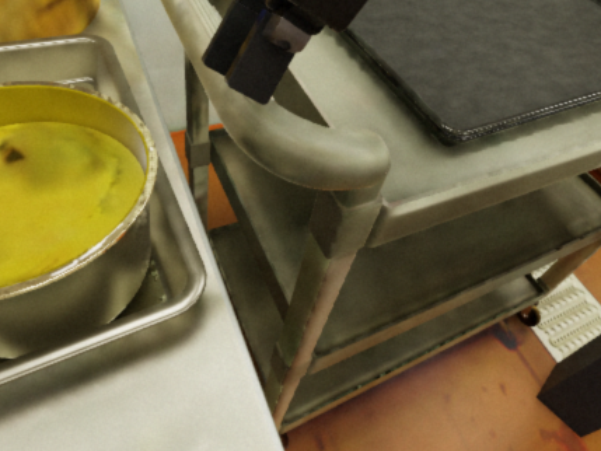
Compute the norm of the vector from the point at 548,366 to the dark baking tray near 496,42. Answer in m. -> 1.049 meters
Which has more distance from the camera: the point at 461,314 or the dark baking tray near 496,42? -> The point at 461,314
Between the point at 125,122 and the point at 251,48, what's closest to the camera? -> The point at 251,48
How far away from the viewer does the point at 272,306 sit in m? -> 1.142 meters
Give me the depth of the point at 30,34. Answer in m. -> 0.552 meters
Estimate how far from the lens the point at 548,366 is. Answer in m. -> 1.335 meters
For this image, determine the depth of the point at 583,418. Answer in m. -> 1.186 meters
